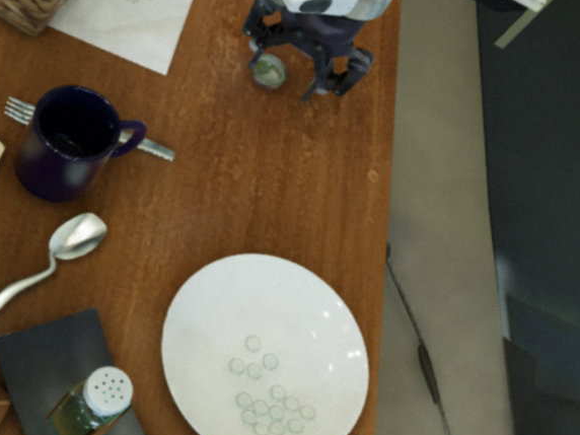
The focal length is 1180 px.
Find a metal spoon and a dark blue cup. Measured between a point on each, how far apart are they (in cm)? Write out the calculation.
Metal spoon: pixel (84, 229), depth ≈ 116.2 cm
Dark blue cup: pixel (76, 148), depth ≈ 120.0 cm
Offset in the image plane ≈ 8.3 cm
Depth offset = 120.0 - 116.2 = 3.8 cm
Total distance = √(offset in the image plane² + depth offset²) = √(8.3² + 3.8²) = 9.1 cm
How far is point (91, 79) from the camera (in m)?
1.25
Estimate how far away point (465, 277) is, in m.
2.37
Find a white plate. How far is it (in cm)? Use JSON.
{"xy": [227, 299], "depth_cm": 118.8}
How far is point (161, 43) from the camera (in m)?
1.31
